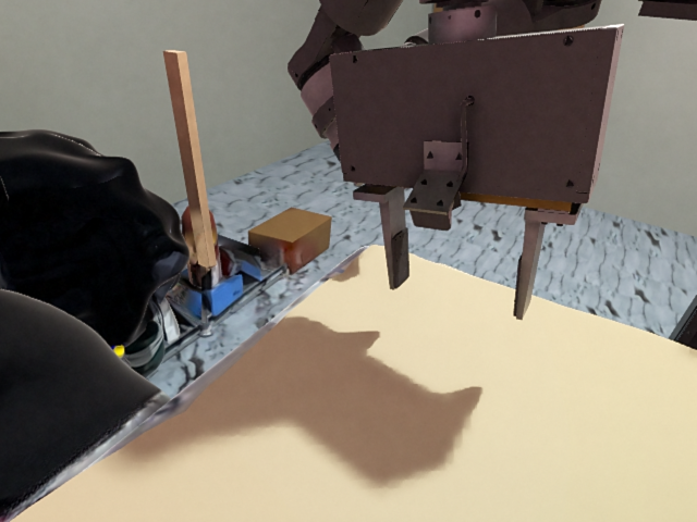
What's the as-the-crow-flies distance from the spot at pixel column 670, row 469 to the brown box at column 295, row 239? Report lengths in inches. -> 57.4 in.
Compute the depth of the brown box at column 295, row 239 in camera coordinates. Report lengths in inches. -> 65.3 in.
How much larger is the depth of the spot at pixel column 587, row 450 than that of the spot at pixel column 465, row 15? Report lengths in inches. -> 2.6 in.
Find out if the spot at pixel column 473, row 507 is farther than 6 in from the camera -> Yep.
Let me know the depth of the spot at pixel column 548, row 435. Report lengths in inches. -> 11.6 in.
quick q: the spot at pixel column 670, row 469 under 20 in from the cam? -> Yep.
